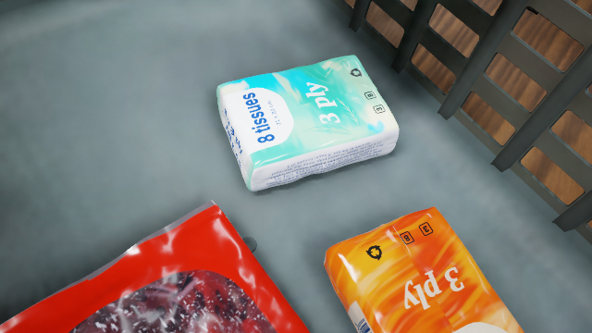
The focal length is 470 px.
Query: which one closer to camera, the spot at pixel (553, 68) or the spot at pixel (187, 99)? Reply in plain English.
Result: The closer one is the spot at pixel (553, 68).
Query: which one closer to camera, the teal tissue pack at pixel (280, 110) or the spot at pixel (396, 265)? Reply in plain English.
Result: The closer one is the spot at pixel (396, 265).
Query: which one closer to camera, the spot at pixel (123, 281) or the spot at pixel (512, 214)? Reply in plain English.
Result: The closer one is the spot at pixel (123, 281).
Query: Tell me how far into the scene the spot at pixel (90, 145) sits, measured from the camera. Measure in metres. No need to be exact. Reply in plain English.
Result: Somewhere near 0.22 m.
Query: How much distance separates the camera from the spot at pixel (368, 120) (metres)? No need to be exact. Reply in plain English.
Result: Somewhere near 0.21 m.
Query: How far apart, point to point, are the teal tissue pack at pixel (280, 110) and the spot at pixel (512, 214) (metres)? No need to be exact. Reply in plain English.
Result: roughly 0.12 m
